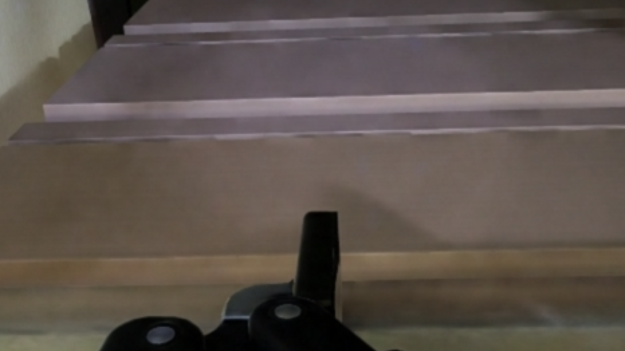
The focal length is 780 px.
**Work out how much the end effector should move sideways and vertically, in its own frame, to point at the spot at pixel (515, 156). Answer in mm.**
27 mm right; 29 mm down.

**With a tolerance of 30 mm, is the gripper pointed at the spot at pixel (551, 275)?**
Nope.

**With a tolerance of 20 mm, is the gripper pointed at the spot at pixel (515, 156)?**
Nope.

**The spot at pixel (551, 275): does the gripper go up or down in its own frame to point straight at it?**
Down.

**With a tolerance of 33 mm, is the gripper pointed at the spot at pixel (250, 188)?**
Nope.

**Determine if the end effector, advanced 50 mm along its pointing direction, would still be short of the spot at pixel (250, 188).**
Yep.

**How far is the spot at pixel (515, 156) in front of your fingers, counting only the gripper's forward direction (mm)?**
123 mm.

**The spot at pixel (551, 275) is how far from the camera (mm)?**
236 mm.

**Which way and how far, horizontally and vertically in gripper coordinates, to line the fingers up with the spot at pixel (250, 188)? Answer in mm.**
71 mm left; 34 mm down.

